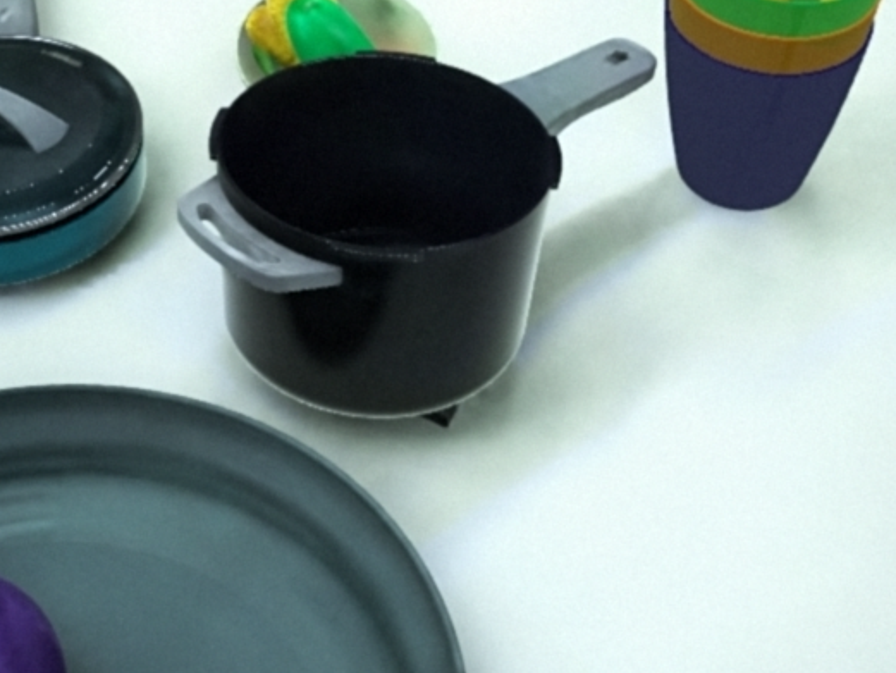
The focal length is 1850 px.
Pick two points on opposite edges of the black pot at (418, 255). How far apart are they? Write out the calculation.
Actual span ≈ 11.8 cm
Edges: (231, 103), (538, 256)
Span in pixels = √((538 − 231)² + (256 − 103)²) = 343 px
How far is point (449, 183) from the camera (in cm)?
68.5
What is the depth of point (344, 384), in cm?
60.9
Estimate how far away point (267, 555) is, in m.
0.593
